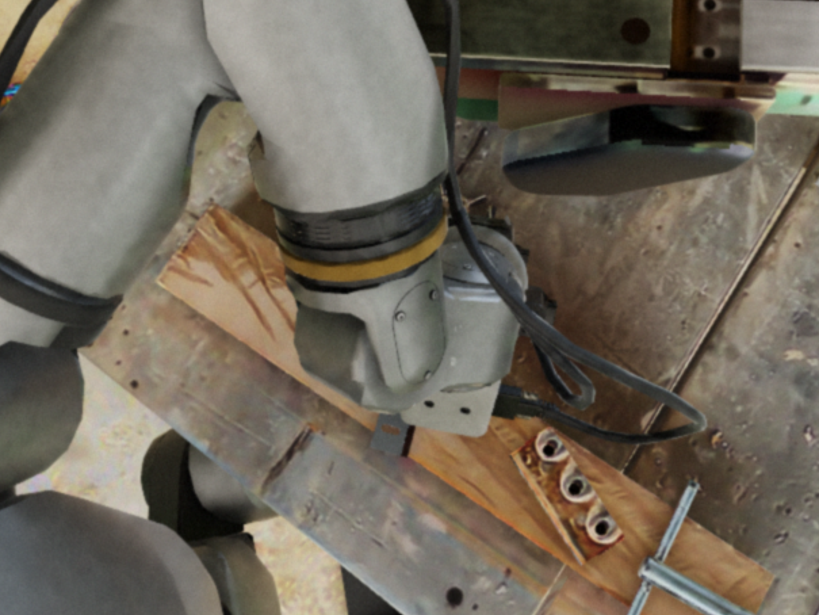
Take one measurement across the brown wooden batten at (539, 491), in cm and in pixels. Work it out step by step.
Real size: about 6.1 cm
Edge pixels: (514, 529), (574, 441)
Size in the image = sqrt((574 - 514)^2 + (529 - 441)^2) = 107 px
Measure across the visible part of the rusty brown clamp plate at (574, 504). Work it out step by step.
Real size: about 7.4 cm
Edge pixels: (529, 440), (603, 552)
Size in the image = sqrt((603 - 529)^2 + (552 - 440)^2) = 134 px
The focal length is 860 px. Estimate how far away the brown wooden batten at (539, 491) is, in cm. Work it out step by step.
Depth = focal length * real size / size in the image = 860 * 6.1 / 107 = 49.0 cm
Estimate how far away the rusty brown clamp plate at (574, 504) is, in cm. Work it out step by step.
Depth = focal length * real size / size in the image = 860 * 7.4 / 134 = 47.5 cm
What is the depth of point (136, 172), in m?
0.259
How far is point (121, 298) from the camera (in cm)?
30.0
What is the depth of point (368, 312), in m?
0.305
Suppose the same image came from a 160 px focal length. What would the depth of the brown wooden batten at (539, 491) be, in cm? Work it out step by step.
Depth = focal length * real size / size in the image = 160 * 6.1 / 107 = 9.1 cm
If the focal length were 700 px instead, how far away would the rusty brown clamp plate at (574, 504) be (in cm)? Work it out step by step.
Depth = focal length * real size / size in the image = 700 * 7.4 / 134 = 38.7 cm
